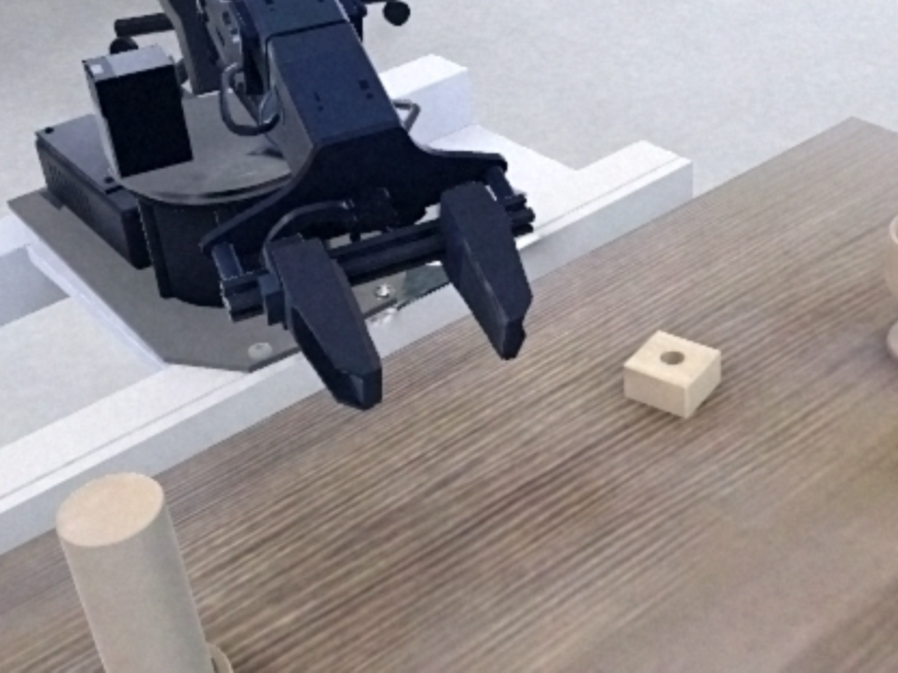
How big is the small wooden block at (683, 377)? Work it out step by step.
Real size: about 3.6 cm
Edge pixels: (630, 358), (714, 388)
Size in the image = sqrt((714 - 630)^2 + (388 - 358)^2) = 89 px
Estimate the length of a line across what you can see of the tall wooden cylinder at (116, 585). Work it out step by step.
Real size: about 2.8 cm
Edge pixels: (80, 596), (183, 567)
Size in the image = sqrt((183 - 80)^2 + (596 - 567)^2) = 107 px
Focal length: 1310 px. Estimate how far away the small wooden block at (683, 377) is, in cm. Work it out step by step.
Distance from the camera = focal length * real size / size in the image = 1310 * 3.6 / 89 = 53.0 cm
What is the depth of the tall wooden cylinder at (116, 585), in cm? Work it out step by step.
Distance from the camera = focal length * real size / size in the image = 1310 * 2.8 / 107 = 34.3 cm
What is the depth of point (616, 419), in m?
0.527
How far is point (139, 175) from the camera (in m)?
0.584
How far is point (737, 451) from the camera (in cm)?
50.6
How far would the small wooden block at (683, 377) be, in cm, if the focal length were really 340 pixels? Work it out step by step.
Distance from the camera = focal length * real size / size in the image = 340 * 3.6 / 89 = 13.8 cm
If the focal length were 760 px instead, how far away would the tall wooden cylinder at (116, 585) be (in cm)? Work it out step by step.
Distance from the camera = focal length * real size / size in the image = 760 * 2.8 / 107 = 19.9 cm
